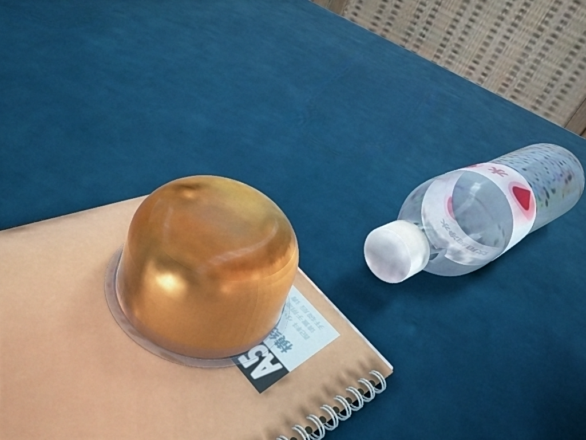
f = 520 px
### How far into the scene is the clear plastic bottle seen at (526, 190), counting from the camera? (in meters)
Around 0.326 metres.

### How far into the scene is point (51, 385), counting from the camera? (in meters)
Around 0.186 metres.

### How far into the scene is the golden-brown dome seen at (208, 252), counting from the camera? (in meters)
Around 0.195 metres.

### How far into the scene is point (367, 340), counting from the camera? (in meters)
Around 0.255 metres.

### How far into the scene is point (572, 402), counting from the camera? (in meters)
Around 0.281 metres.

### How far into the scene is point (575, 277), counting from the camera? (in meters)
Around 0.382 metres.

### Compared with point (83, 302), is point (59, 36) closer to the camera? Yes or no?
No.

### Distance of point (521, 338) from the lens? (in meters)
The camera is 0.307 metres from point (521, 338).

